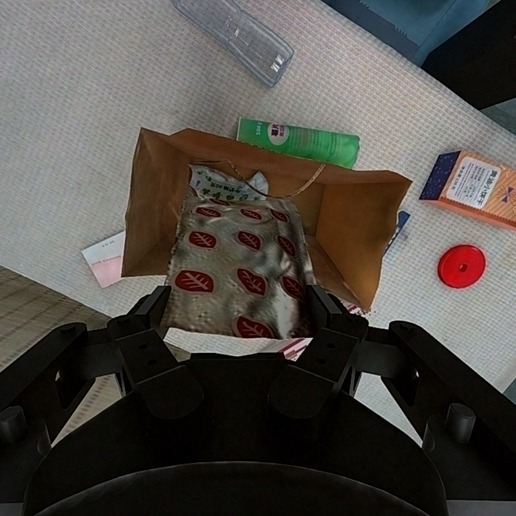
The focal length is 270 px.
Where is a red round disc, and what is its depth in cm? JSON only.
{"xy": [467, 275], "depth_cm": 55.6}
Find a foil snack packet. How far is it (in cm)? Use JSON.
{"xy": [213, 250], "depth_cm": 17.2}
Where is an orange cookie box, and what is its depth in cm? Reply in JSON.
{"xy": [502, 195], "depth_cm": 47.7}
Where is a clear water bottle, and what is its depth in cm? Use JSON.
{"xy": [222, 23], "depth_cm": 41.2}
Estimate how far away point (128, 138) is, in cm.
50.0
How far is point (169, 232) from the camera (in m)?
0.418
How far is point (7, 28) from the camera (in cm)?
45.7
